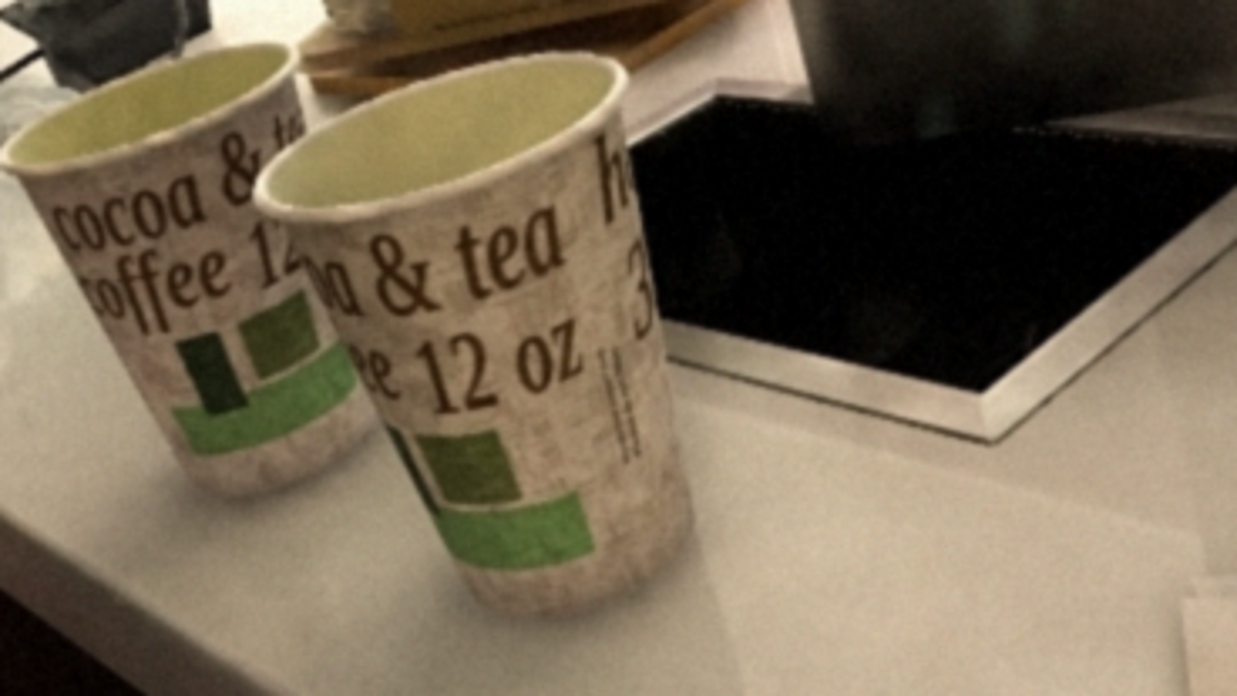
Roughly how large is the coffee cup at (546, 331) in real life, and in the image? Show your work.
True span ≈ 13.2 cm
Endpoints: (411, 84), (671, 559)
Span in pixels = √((671 - 411)² + (559 - 84)²) = 542 px
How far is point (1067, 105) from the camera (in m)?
0.60
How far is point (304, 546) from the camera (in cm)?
48.1
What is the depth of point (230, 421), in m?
0.51
